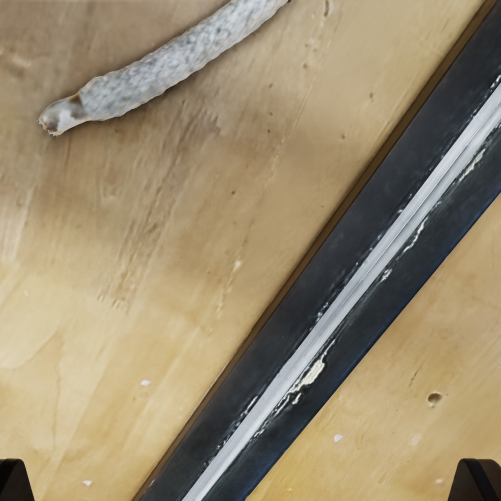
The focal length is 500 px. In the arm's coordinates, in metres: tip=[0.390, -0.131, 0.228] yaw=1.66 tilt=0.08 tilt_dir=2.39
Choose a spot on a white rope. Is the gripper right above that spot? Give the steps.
White rope: pixel (200, 42)
Going straight down, the gripper lands at: (228, 185)
Error right in the picture ≈ -0.011 m
Error up in the picture ≈ 0.075 m
Picture right, in the arm's axes = (cos(yaw), sin(yaw)) = (cos(1.66), sin(1.66)) = (-0.089, 0.996)
Picture up, in the arm's axes = (-sin(yaw), cos(yaw)) = (-0.996, -0.089)
Move = error right × picture right + error up × picture up = -0.011 × (-0.089, 0.996) + 0.075 × (-0.996, -0.089) = (-0.074, -0.018) m
Goal = tip + move = (0.390, -0.131) + (-0.074, -0.018) = (0.316, -0.149) m
Length of the move = √((-0.074)² + (-0.018)²) = 0.076 m
Lined up (within 0.02 m)? 0.076 ≥ 0.02, so no
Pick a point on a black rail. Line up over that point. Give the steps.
Black rail: pixel (327, 301)
Going straight down, the gripper lands at: (228, 185)
Error right in the picture ≈ 0.059 m
Error up in the picture ≈ -0.071 m
Picture right, in the arm's axes = (cos(yaw), sin(yaw)) = (cos(1.66), sin(1.66)) = (-0.089, 0.996)
Picture up, in the arm's axes = (-sin(yaw), cos(yaw)) = (-0.996, -0.089)
Move = error right × picture right + error up × picture up = 0.059 × (-0.089, 0.996) + (-0.071) × (-0.996, -0.089) = (0.065, 0.065) m
Goal = tip + move = (0.390, -0.131) + (0.065, 0.065) = (0.455, -0.066) m
Length of the move = √(0.065² + 0.065²) = 0.092 m
Lined up already (within 0.02 m)? 0.092 ≥ 0.02, so no
